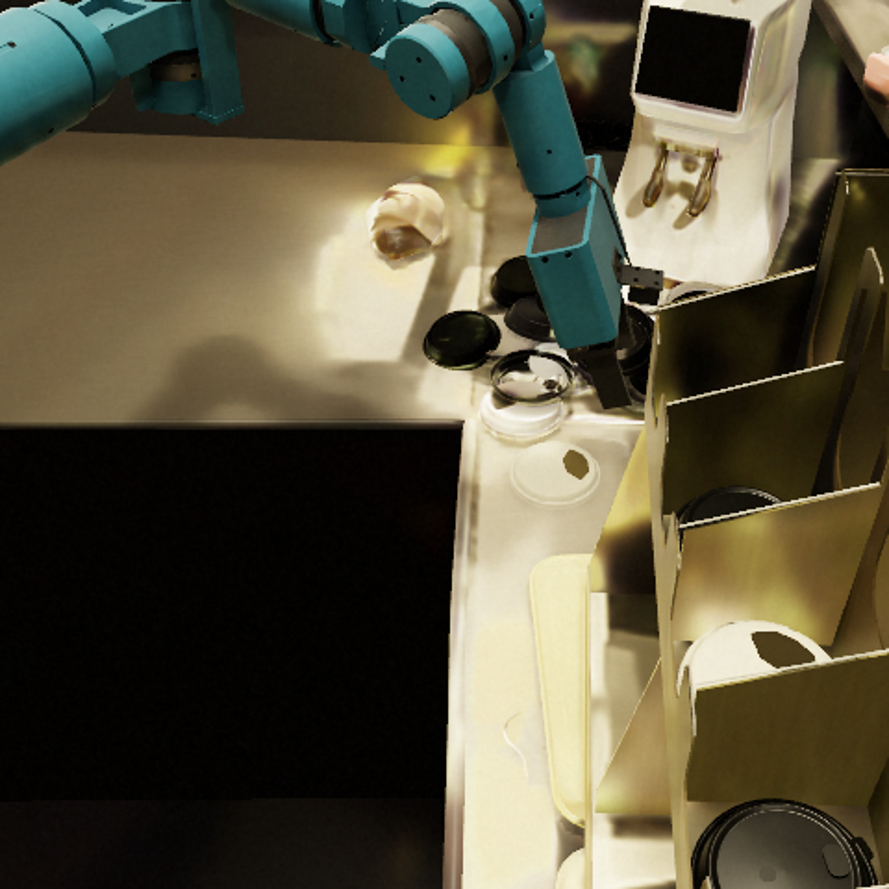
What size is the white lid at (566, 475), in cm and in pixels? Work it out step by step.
Real size ≈ 9.0 cm
Endpoints: (509, 475), (601, 475)
Size in pixels = 601 − 509 = 92 px
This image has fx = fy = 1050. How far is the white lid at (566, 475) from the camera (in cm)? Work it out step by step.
Distance = focal length × real size ÷ size in pixels = 1050 × 9.0 ÷ 92 = 102.7 cm
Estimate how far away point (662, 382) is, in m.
0.750
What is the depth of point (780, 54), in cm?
113.0
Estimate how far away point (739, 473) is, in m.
0.670
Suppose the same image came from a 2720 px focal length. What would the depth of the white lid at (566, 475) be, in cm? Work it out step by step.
Distance = focal length × real size ÷ size in pixels = 2720 × 9.0 ÷ 92 = 266.1 cm
